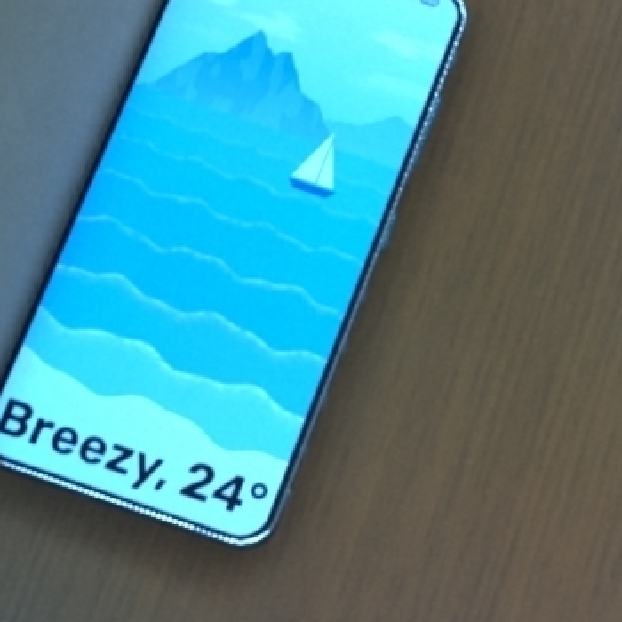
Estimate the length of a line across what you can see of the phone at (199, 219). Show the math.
True size ≈ 7.2 cm
Endpoints: (85, 176), (369, 284)
Apparent size = √((369 - 85)² + (284 - 176)²) = 304 px
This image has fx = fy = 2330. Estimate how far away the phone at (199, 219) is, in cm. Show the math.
Depth = focal length × true size / apparent size = 2330 × 7.2 / 304 = 55.2 cm
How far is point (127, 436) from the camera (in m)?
0.528
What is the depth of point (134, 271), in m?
0.540
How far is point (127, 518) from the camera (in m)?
0.531
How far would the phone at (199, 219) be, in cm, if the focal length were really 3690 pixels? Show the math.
Depth = focal length × true size / apparent size = 3690 × 7.2 / 304 = 87.4 cm
